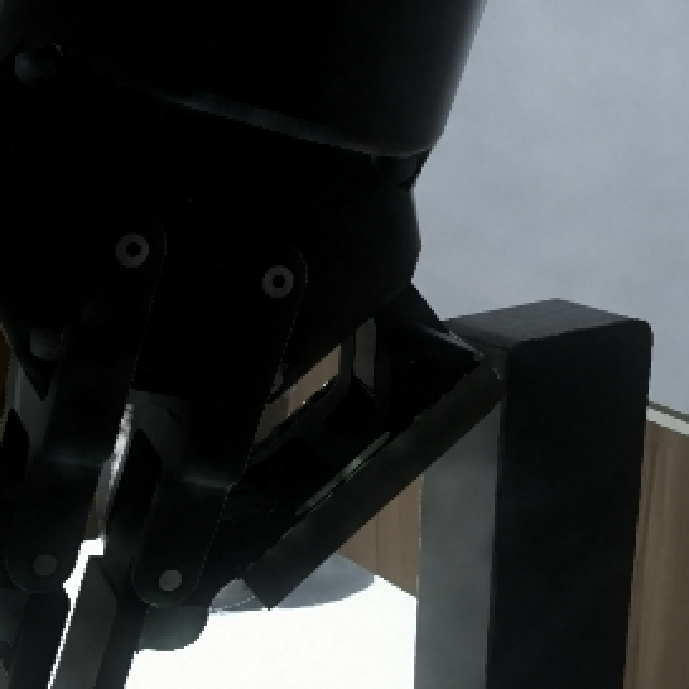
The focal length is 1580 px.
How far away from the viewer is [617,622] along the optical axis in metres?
0.399

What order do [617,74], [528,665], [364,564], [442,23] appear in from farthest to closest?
[364,564]
[617,74]
[528,665]
[442,23]

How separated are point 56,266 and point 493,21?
0.678 metres

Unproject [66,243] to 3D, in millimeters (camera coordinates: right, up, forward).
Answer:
(-44, 16, 252)

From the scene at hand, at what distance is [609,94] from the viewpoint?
2.716 ft

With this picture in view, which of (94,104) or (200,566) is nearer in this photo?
(94,104)

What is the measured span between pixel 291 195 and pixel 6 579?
8.1 cm

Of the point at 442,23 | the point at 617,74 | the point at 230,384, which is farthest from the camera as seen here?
the point at 617,74

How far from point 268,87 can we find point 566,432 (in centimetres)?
16.5

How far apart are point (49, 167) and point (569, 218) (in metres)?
0.648

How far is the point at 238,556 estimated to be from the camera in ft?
0.925

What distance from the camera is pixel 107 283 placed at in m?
0.250

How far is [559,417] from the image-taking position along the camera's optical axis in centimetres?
36.6

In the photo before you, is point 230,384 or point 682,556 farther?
point 682,556

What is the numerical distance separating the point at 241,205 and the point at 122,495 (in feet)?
0.211

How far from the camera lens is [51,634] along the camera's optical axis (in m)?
0.273

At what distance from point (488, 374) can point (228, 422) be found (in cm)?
5.0

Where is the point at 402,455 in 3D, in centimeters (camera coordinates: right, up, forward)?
(1.0, -2.0, 28.4)

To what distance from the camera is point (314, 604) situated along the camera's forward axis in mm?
520

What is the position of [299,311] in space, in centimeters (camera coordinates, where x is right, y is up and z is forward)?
(-0.8, 0.6, 27.0)

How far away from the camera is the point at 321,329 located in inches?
10.76

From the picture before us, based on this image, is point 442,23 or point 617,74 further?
point 617,74

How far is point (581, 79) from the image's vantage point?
2.767 ft
